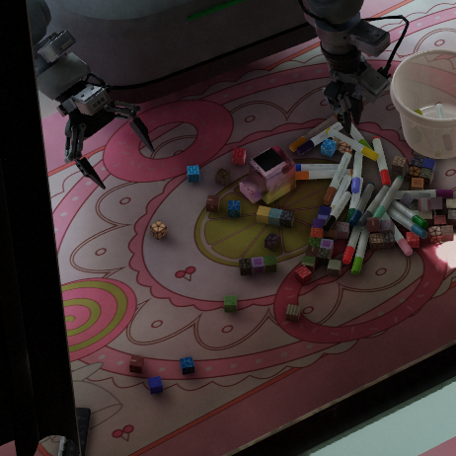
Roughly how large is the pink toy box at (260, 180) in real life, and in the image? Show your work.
Real size ≈ 10.3 cm
Endpoints: (241, 192), (292, 161)
Apparent size = sqrt((292 - 241)^2 + (192 - 161)^2) = 60 px
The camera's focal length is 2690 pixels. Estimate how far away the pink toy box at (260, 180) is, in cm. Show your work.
Distance = focal length * real size / apparent size = 2690 * 10.3 / 60 = 461.8 cm
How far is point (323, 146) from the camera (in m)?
4.53
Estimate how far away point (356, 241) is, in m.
4.41
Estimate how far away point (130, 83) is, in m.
4.52
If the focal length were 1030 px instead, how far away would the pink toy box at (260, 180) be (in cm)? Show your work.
Distance = focal length * real size / apparent size = 1030 * 10.3 / 60 = 176.8 cm
